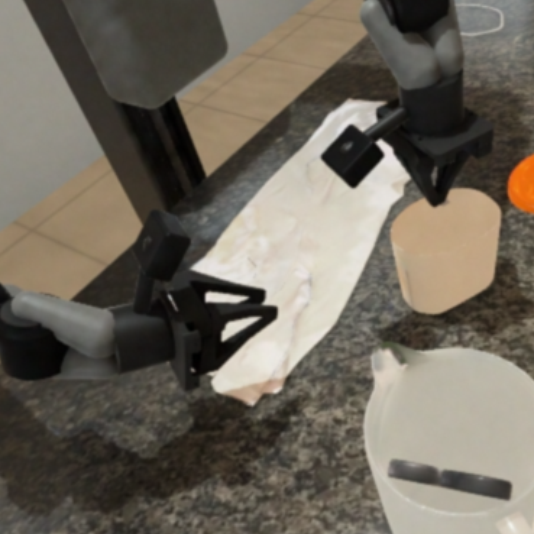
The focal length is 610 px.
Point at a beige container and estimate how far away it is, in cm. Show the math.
Position in the image: (450, 252)
Opposite edges: (396, 261), (497, 240)
Span in pixels = √((497 - 396)² + (261 - 240)²) = 103 px
Physical span ≈ 10.9 cm
Distance from the camera = focal length × physical span / span in pixels = 610 × 10.9 / 103 = 64.6 cm
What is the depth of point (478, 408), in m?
0.480
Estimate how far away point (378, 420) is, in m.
0.438
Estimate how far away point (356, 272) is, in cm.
74.6
